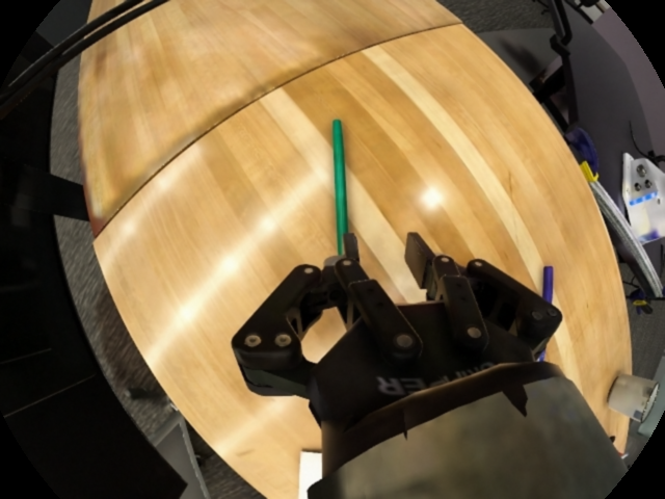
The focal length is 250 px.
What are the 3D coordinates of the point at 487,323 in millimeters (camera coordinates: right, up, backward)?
(60, -29, -83)

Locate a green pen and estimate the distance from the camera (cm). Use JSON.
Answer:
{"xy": [342, 207], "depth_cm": 20.5}

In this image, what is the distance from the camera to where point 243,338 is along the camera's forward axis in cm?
7.7

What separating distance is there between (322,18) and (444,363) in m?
0.378

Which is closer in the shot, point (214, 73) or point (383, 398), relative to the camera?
point (383, 398)

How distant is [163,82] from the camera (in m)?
0.224

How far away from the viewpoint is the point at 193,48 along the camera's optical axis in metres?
0.228

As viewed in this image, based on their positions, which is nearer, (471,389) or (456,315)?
(471,389)

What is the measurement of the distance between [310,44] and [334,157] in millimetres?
164

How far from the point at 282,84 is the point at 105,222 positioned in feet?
0.828

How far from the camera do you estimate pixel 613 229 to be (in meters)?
0.270

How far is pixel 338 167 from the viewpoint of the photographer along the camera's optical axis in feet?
0.681

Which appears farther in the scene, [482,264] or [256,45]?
[256,45]

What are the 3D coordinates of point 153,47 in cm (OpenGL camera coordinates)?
(-27.2, 30.7, -22.9)

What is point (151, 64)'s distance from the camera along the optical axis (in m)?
0.226

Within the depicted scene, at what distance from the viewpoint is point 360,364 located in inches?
2.81

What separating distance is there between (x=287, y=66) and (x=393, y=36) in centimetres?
14.1

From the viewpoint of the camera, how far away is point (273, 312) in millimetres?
90
